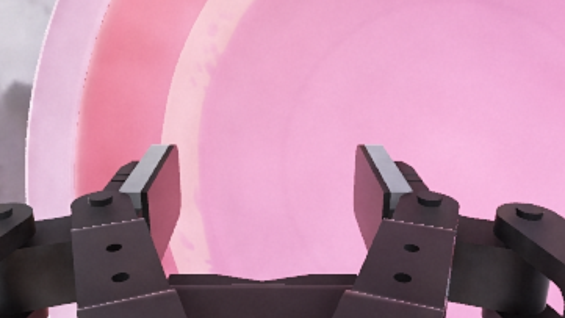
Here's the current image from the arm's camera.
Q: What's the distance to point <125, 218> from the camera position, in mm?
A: about 104mm
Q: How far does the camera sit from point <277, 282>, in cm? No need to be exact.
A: about 9cm
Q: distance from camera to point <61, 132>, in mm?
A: about 271mm
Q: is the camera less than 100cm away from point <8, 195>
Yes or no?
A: yes
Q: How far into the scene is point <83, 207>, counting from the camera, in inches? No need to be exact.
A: about 4in
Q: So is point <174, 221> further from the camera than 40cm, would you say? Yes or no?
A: no
